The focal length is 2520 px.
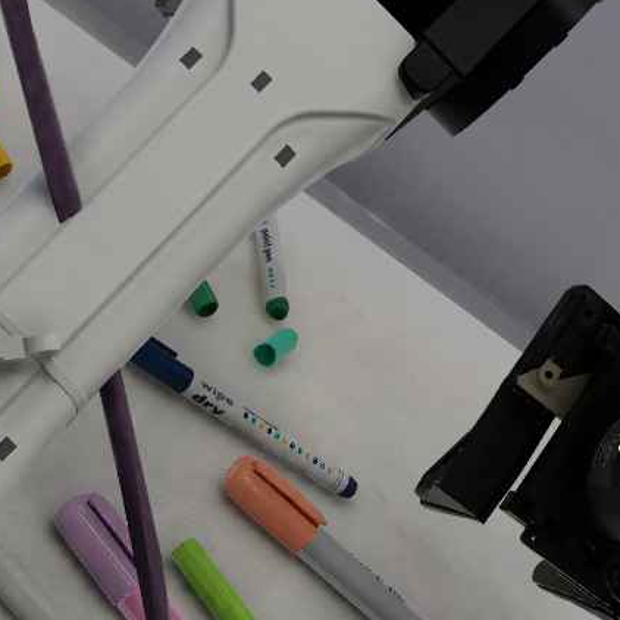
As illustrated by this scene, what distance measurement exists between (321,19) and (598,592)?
454mm

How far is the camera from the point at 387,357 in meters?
1.32

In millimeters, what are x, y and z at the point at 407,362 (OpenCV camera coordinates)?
(52, 27, 1334)

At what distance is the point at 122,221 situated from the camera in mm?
608

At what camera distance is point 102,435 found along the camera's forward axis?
1.06 meters

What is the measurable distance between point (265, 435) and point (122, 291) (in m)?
0.54

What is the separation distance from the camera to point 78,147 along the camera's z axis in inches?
24.11

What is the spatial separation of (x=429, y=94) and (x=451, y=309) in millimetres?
776

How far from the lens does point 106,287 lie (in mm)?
604

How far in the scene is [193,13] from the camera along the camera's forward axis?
24.71 inches

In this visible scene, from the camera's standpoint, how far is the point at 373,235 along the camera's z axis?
1.45m

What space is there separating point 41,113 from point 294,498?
511 millimetres

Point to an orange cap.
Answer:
(298, 512)

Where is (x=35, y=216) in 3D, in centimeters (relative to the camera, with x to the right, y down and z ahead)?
(-6.5, -2.2, 60.4)

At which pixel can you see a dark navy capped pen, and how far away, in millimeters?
(265,432), 1141 millimeters

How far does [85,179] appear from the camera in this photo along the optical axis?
60.9cm
